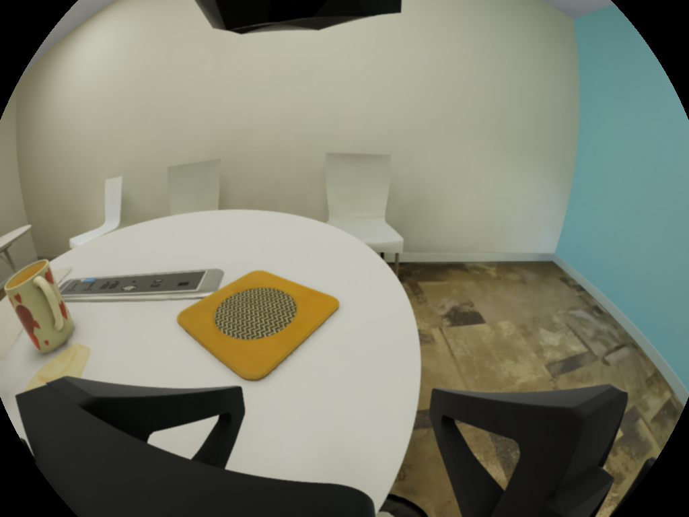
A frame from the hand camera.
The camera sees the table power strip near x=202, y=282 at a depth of 327 mm.
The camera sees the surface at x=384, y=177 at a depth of 1564 mm.
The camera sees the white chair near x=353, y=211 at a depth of 1623 mm.
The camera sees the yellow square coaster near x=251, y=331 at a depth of 248 mm.
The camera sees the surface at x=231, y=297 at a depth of 300 mm.
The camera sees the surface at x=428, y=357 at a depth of 1124 mm.
